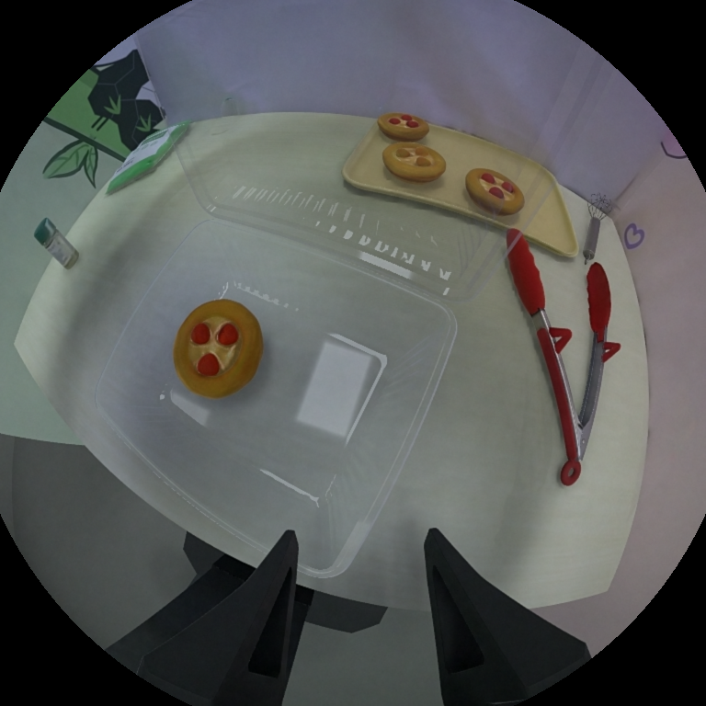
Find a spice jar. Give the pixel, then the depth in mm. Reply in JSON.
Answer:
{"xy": [69, 257], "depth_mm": 222}

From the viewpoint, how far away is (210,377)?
0.534 ft

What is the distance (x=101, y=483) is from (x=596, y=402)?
1.658 meters

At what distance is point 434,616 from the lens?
6.2 centimetres

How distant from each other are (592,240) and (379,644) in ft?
4.576

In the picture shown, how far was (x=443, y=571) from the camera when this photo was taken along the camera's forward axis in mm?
64

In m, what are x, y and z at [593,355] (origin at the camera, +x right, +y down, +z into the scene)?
(0.241, 0.002, 0.191)

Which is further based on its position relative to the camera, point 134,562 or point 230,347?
point 134,562

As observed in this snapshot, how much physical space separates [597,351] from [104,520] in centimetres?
175.7

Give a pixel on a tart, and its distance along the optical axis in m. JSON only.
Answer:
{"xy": [213, 331], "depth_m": 0.174}

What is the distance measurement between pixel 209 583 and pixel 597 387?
476 mm

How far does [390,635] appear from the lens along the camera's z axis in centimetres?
62.5

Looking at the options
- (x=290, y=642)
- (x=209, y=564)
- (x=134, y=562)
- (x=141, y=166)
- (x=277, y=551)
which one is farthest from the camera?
(x=134, y=562)

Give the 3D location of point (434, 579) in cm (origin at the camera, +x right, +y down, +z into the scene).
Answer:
(3.0, 8.4, 7.1)

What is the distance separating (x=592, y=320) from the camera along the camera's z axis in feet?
0.676

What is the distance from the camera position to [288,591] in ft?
0.222

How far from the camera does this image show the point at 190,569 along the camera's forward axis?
692 millimetres

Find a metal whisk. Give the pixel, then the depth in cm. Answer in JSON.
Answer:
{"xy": [595, 227], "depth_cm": 23.4}

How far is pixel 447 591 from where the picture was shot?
66 millimetres

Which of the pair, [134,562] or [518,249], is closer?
[518,249]
